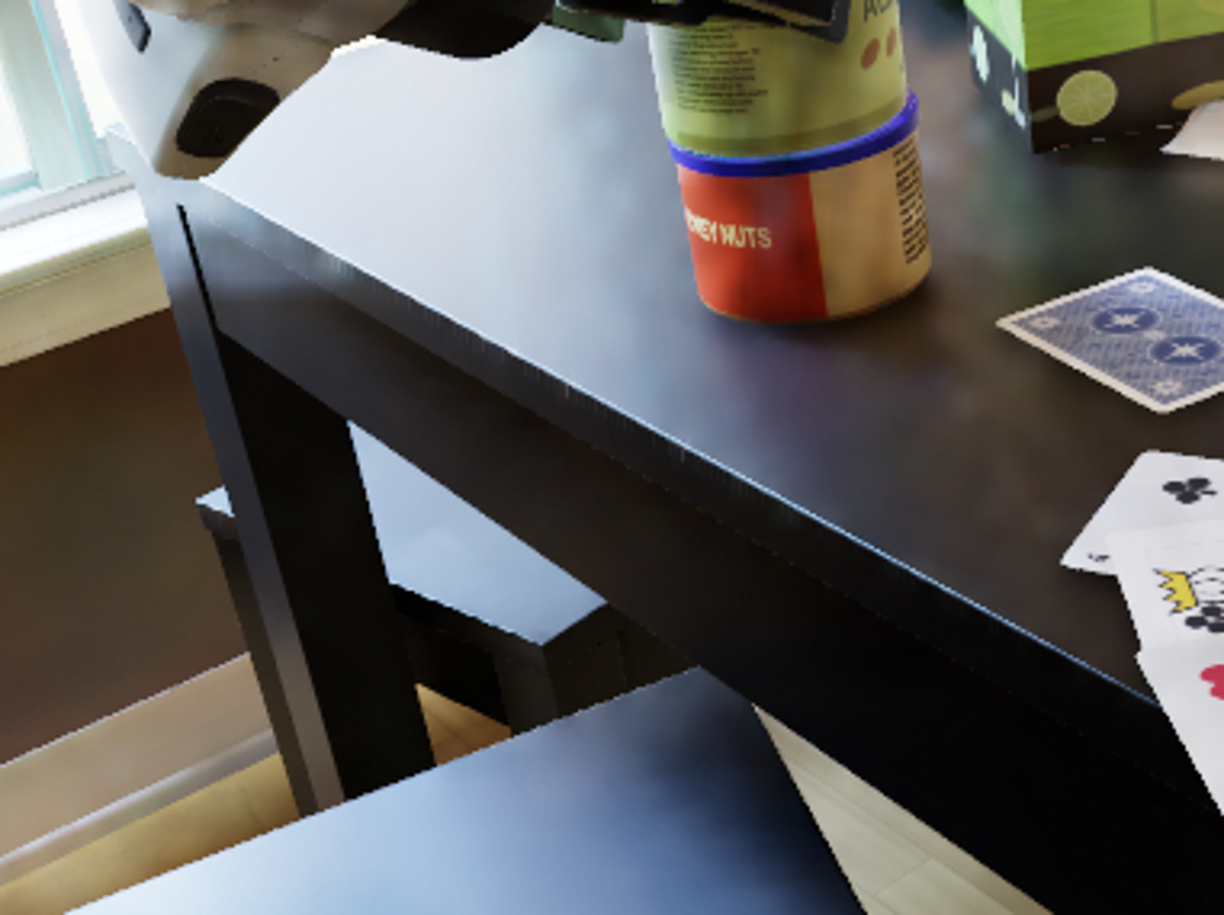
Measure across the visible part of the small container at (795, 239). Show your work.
Real span ≈ 8.2 cm
Opposite edges: (691, 252), (925, 220)
Span in the image = √((925 - 691)² + (252 - 220)²) = 236 px
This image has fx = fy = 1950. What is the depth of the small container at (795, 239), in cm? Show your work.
Distance = focal length · real span / span in the image = 1950 · 8.2 / 236 = 67.8 cm
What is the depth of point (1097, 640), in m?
0.475
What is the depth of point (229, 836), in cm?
171.0
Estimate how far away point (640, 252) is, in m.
0.754
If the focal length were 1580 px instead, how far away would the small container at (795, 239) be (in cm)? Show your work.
Distance = focal length · real span / span in the image = 1580 · 8.2 / 236 = 54.9 cm
